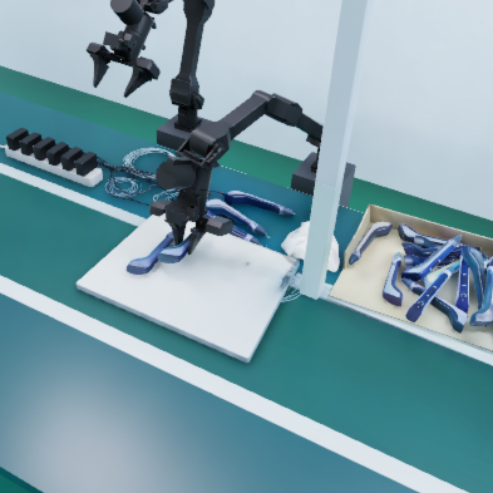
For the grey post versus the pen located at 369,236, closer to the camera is the grey post.
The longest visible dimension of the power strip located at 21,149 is 0.29 m.
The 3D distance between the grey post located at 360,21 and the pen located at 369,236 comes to 0.64 m.
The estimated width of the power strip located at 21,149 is 0.09 m.
